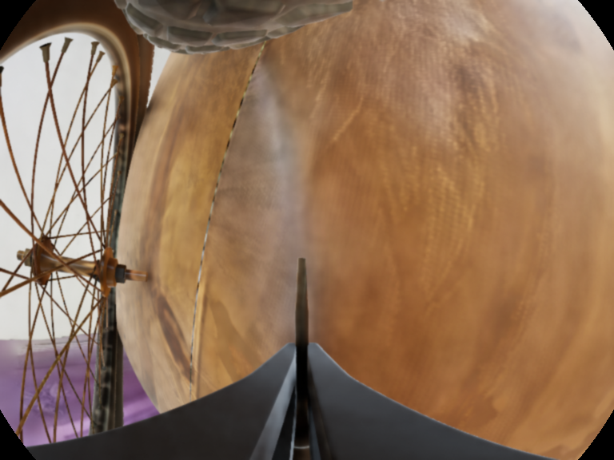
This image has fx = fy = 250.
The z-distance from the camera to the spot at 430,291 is 7.3 centimetres.
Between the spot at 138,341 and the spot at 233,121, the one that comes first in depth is the spot at 233,121.
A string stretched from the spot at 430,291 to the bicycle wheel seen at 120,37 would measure 25.0 centimetres.
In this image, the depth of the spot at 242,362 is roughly 11.9 centimetres.
